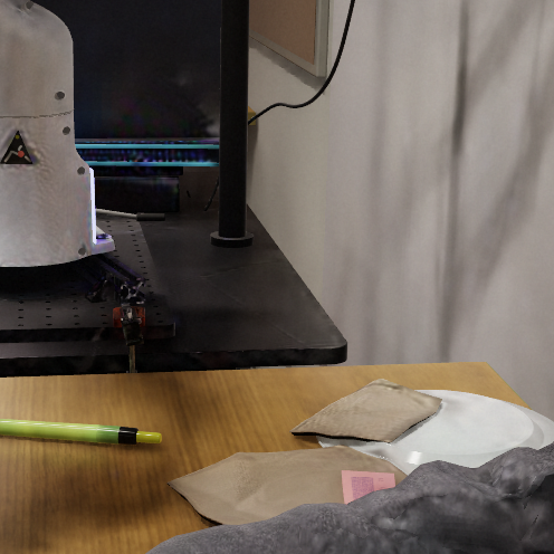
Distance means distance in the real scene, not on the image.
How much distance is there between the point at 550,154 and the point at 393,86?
1.929 ft

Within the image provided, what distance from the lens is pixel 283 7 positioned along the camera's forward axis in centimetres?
255.5

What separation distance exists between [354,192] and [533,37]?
781mm

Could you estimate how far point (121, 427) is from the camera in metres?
0.997

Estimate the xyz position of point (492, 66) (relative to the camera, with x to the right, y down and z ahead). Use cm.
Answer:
(22.7, -22.2, 143.5)

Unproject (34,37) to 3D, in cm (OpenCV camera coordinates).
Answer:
(-22.4, -22.1, 124.8)

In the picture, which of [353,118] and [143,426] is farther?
[353,118]

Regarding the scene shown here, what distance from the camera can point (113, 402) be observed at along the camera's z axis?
1.085 meters

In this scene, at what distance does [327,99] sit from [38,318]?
1.113m

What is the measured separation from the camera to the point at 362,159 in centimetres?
202.3

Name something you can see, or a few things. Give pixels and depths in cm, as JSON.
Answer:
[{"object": "green highlighter", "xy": [121, 432], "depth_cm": 99.3}, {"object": "brown napkin", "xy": [372, 417], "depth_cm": 101.8}]

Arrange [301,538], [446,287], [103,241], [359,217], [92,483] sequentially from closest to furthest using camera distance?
[301,538], [92,483], [103,241], [446,287], [359,217]

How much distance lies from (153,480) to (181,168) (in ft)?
2.862

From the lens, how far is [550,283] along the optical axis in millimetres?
1281

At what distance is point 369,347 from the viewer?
1.999m

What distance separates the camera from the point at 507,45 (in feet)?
4.548

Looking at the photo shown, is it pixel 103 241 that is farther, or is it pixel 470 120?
pixel 470 120

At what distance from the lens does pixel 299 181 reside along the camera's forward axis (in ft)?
8.267
